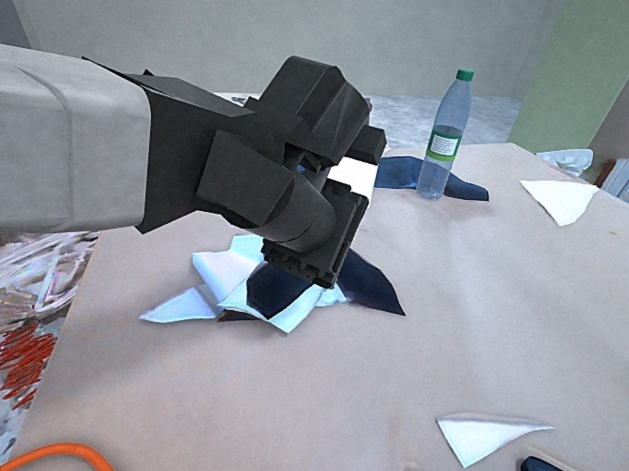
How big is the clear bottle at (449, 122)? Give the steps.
Real size: about 25.9 cm
Endpoints: (425, 197), (464, 80)
Size in the image = sqrt((464 - 425)^2 + (197 - 80)^2) = 123 px
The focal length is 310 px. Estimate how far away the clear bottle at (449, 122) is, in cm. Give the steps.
Distance from the camera = focal length * real size / size in the image = 310 * 25.9 / 123 = 65.3 cm
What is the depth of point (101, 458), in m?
0.280
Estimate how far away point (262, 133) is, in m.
0.155
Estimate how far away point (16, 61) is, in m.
0.093
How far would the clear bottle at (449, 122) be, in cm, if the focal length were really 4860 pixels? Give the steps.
Distance from the camera = focal length * real size / size in the image = 4860 * 25.9 / 123 = 1023.4 cm
